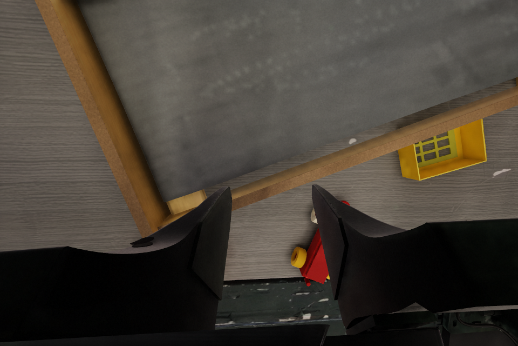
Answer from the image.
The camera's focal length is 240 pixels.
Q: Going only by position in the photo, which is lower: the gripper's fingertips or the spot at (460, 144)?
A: the gripper's fingertips
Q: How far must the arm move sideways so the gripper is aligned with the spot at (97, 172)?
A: left: 20.8 cm
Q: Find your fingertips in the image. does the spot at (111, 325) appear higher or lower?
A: lower
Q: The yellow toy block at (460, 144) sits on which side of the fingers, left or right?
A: right
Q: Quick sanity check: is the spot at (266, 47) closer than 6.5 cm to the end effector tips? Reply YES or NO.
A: NO
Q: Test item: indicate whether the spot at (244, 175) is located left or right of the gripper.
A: left
